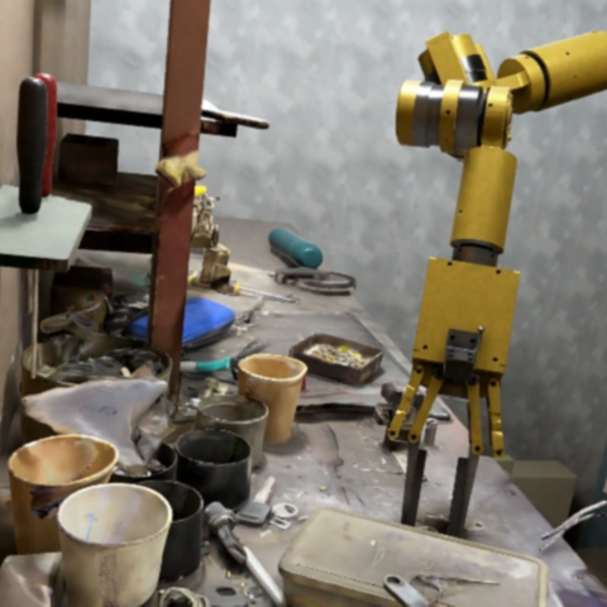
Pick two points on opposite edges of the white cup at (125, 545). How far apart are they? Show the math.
Real span ~ 6.5 cm
Endpoints: (61, 545), (164, 545)
Span in pixels = 164 - 61 = 103 px
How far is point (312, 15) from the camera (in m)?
1.92
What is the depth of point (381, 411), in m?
0.85
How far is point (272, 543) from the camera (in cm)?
66.6
